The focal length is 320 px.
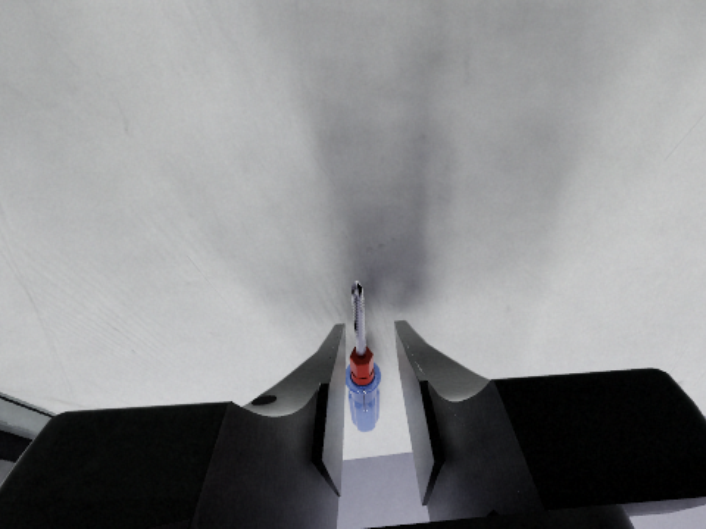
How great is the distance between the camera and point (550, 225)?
0.121m

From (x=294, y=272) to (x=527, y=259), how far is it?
0.100 metres

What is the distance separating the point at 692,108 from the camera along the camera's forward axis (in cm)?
8.9

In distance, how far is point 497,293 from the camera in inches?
5.95

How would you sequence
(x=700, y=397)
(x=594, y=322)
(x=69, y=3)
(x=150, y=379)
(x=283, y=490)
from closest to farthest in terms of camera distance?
(x=283, y=490) → (x=69, y=3) → (x=594, y=322) → (x=150, y=379) → (x=700, y=397)

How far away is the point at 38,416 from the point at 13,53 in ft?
0.959

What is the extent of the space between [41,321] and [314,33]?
0.176 m

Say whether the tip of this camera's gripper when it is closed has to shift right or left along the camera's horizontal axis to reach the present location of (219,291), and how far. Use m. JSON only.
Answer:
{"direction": "left", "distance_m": 0.065}

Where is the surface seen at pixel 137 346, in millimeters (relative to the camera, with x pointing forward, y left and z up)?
(179, 110, -42)

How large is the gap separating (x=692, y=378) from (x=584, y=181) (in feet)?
0.827

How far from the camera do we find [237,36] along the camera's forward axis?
0.261 ft

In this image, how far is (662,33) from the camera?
0.249ft

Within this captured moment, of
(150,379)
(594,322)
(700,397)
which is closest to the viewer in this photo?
(594,322)

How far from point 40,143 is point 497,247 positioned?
0.154 meters

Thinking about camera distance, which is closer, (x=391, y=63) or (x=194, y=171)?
(x=391, y=63)

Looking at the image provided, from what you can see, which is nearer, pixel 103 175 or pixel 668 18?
pixel 668 18

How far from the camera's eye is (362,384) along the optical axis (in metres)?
0.179

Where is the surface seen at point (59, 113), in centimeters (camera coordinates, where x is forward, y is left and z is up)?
(9.3, 7.7, 4.0)

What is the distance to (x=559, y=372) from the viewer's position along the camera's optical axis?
0.710 ft

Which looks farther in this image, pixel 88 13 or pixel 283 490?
pixel 88 13

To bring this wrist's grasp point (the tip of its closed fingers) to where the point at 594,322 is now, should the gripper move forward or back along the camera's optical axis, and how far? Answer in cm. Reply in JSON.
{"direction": "forward", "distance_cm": 2.5}

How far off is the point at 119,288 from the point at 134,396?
0.379ft

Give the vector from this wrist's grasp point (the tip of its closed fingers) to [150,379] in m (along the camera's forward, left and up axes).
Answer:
(0.060, 0.128, -0.043)

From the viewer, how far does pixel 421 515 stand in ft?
1.143

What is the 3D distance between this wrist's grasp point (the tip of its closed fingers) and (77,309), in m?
0.129

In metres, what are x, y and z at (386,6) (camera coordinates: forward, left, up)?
(0.074, -0.008, 0.060)

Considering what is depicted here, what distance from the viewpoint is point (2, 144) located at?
0.328ft
